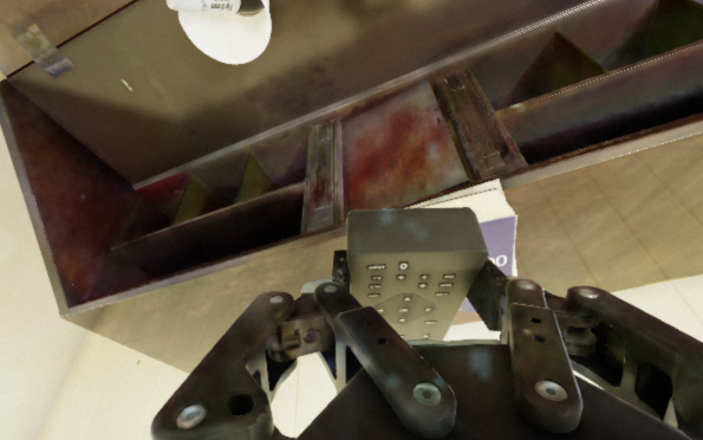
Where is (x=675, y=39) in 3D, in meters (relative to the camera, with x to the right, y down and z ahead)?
(0.400, -0.222, 0.429)

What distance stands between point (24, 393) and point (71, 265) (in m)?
0.522

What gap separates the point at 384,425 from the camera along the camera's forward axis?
0.231 feet

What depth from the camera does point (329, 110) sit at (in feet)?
1.740

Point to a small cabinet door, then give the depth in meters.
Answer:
(409, 165), 0.408 meters

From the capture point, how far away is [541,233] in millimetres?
374

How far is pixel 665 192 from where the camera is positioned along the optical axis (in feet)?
1.095

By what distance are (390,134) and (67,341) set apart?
0.967m

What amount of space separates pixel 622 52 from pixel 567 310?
0.542 meters

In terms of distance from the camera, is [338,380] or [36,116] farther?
[36,116]

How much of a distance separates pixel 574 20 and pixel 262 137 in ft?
1.529

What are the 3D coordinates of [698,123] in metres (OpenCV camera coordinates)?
(0.285, -0.079, 0.284)

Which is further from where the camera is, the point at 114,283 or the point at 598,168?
the point at 114,283

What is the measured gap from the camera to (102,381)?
778mm

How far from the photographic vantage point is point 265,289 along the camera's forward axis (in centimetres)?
43.8

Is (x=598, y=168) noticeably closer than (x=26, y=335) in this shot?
Yes

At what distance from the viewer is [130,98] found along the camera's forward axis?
20.04 inches

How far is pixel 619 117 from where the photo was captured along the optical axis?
1.343ft
